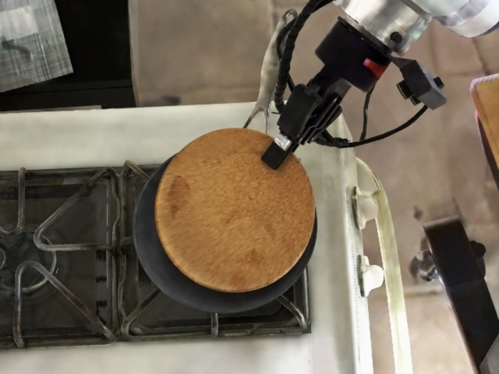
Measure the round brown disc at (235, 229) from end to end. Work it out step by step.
Actual size ≈ 18.2 cm
Edge pixels: (235, 127), (235, 292)
Size in pixels = 292 − 127 = 165 px
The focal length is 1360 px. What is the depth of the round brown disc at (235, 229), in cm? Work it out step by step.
Distance from the camera = focal length × actual size ÷ size in pixels = 1360 × 18.2 ÷ 165 = 150.0 cm
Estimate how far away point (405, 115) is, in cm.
264.4
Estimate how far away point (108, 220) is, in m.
1.61
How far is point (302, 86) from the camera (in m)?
1.43
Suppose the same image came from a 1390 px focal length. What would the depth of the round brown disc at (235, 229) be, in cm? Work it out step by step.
Distance from the camera = focal length × actual size ÷ size in pixels = 1390 × 18.2 ÷ 165 = 153.3 cm
